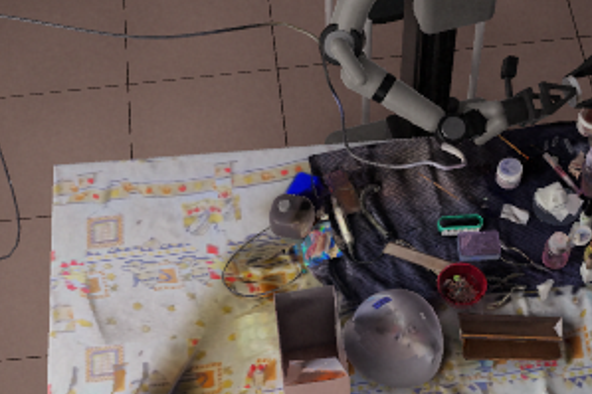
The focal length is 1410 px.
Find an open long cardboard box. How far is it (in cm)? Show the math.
Location: (541, 331)
Opposite edges: (459, 336), (561, 336)
Size in the image = 561 - 459 = 102 px
Actual size ≈ 20.8 cm
Distance from the camera = focal length × actual size / size in the image = 1410 × 20.8 / 102 = 287.5 cm
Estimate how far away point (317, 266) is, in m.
2.920
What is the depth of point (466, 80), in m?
4.131
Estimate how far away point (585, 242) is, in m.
2.804
